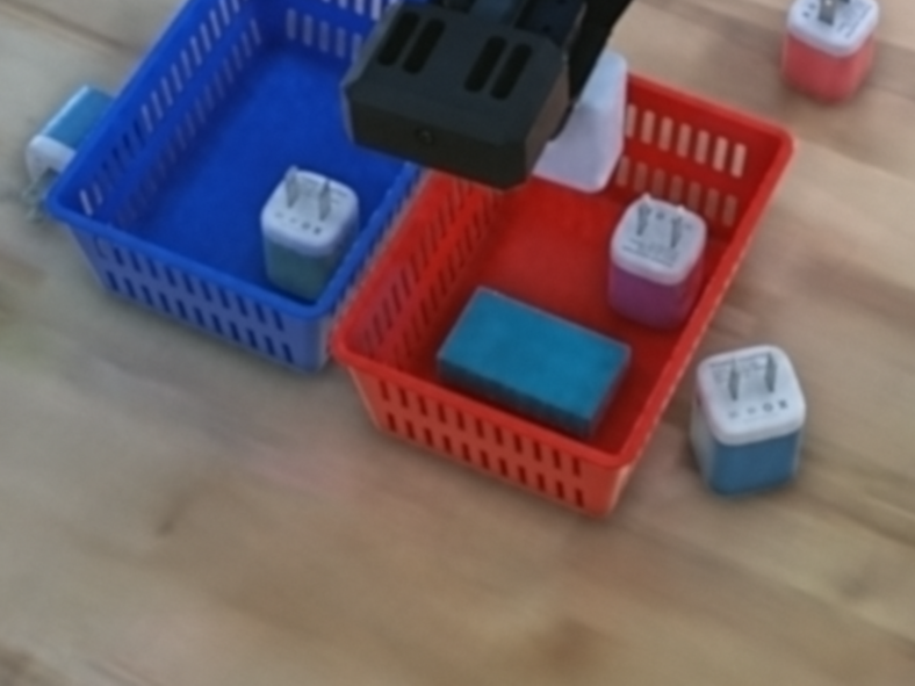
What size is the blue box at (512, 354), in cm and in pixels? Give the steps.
Real size ~ 6.0 cm
Opposite edges: (453, 330), (614, 397)
Size in the image = sqrt((614 - 453)**2 + (397 - 330)**2) = 174 px
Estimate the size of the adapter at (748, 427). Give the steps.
Real size ~ 5.0 cm
Opposite edges: (732, 351), (762, 489)
Size in the image = sqrt((762 - 732)**2 + (489 - 351)**2) = 141 px
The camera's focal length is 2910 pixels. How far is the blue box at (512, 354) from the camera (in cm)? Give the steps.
Distance = focal length * real size / size in the image = 2910 * 6.0 / 174 = 100.3 cm
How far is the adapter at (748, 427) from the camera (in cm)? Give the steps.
Distance = focal length * real size / size in the image = 2910 * 5.0 / 141 = 103.2 cm
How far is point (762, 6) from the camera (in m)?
1.13
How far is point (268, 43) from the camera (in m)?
1.11
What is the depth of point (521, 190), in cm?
106.7
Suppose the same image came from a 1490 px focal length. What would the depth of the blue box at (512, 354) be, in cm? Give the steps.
Distance = focal length * real size / size in the image = 1490 * 6.0 / 174 = 51.4 cm
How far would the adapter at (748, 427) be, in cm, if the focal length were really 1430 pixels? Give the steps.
Distance = focal length * real size / size in the image = 1430 * 5.0 / 141 = 50.7 cm
